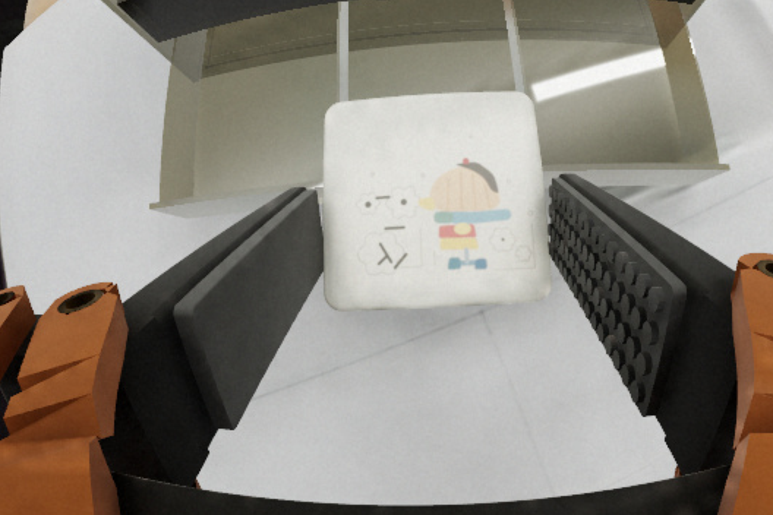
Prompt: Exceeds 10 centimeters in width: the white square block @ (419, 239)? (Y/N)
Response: N

